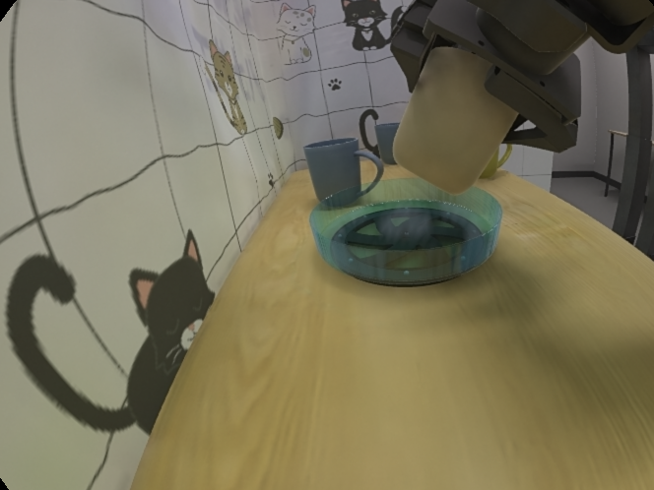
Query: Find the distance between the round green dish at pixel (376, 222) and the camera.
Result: 32.6cm
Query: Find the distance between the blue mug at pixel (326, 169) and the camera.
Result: 39.9cm
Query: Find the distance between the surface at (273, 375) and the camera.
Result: 17.2cm
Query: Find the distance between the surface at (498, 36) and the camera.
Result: 9.4cm
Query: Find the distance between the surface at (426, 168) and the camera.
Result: 18.3cm
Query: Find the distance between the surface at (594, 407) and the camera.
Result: 8.7cm
